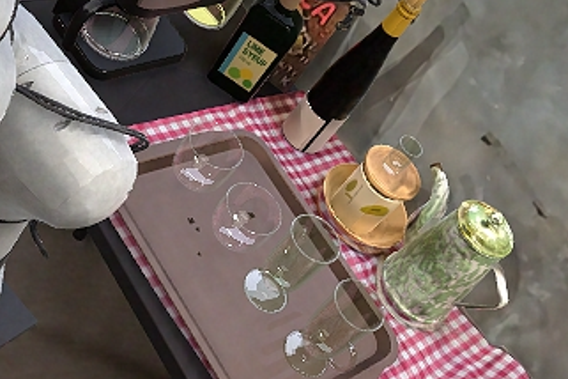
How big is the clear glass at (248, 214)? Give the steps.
Actual size ≈ 10.1 cm
Opposite edges: (221, 242), (270, 193)
Apparent size = √((270 − 221)² + (242 − 193)²) = 69 px
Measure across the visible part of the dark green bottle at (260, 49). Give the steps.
Actual size ≈ 8.3 cm
Opposite edges: (233, 32), (279, 62)
Apparent size = √((279 − 233)² + (62 − 32)²) = 55 px
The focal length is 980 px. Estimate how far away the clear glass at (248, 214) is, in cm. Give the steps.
Depth = focal length × actual size ÷ apparent size = 980 × 10.1 ÷ 69 = 143.4 cm
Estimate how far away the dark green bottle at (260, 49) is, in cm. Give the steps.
Depth = focal length × actual size ÷ apparent size = 980 × 8.3 ÷ 55 = 147.9 cm
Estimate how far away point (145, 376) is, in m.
2.012
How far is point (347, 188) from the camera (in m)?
1.478
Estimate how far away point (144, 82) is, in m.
1.483
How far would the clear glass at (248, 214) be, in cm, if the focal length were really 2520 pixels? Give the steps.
Depth = focal length × actual size ÷ apparent size = 2520 × 10.1 ÷ 69 = 368.9 cm
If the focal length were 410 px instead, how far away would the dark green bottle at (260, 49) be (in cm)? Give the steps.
Depth = focal length × actual size ÷ apparent size = 410 × 8.3 ÷ 55 = 61.9 cm
